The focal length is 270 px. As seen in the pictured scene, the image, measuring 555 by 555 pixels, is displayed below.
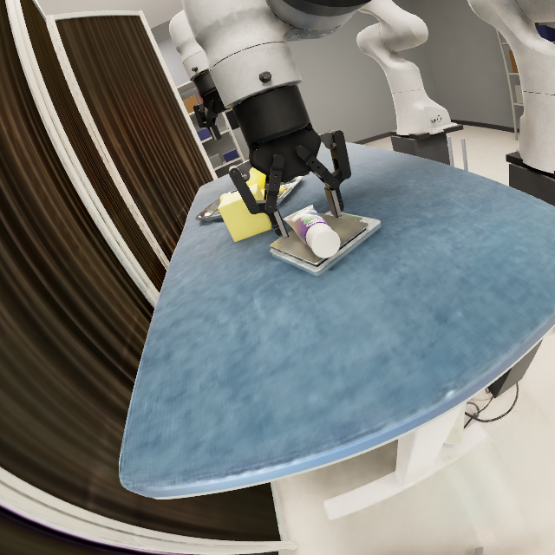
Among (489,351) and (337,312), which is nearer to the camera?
(489,351)

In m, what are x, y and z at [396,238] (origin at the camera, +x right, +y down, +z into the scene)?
(0.146, -0.048, 0.306)

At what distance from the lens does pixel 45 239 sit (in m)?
0.289

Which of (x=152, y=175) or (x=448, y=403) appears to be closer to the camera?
(x=448, y=403)

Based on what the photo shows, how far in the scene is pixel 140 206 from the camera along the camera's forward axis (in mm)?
913

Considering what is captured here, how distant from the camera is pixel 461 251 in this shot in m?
0.244

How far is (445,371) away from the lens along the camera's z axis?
15.8 centimetres

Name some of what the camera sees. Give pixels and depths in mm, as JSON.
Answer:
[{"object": "toothpaste tube", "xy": [310, 218], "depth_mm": 319}]

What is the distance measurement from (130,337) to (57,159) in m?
0.370

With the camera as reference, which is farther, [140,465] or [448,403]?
[140,465]

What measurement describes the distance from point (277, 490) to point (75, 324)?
0.787 metres

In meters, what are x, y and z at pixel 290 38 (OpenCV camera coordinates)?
(0.015, -0.271, 0.222)

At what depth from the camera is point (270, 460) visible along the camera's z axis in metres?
0.154

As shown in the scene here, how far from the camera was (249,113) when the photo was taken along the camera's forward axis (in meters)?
0.230

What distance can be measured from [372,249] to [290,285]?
0.106 metres

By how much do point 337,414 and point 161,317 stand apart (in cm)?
27.7

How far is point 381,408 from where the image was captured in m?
0.158

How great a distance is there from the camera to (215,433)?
18.4cm
